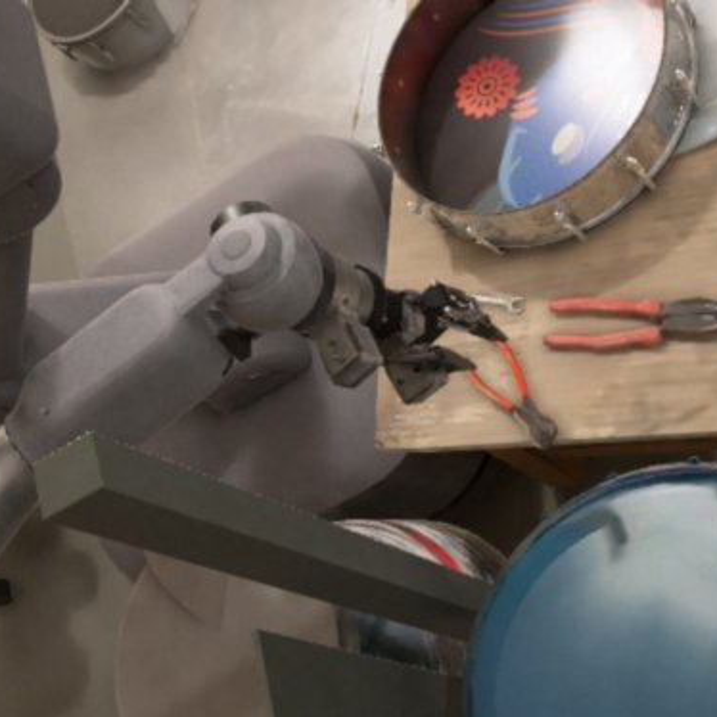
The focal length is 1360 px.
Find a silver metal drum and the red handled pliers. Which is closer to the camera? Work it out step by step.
Silver metal drum: at (585, 87), depth ≈ 141.2 cm
Red handled pliers: at (696, 315), depth ≈ 127.9 cm
Comparison: 127.9 < 141.2
Closer to the camera: red handled pliers
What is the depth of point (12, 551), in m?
2.40
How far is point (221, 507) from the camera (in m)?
0.93
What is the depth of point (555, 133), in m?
1.42
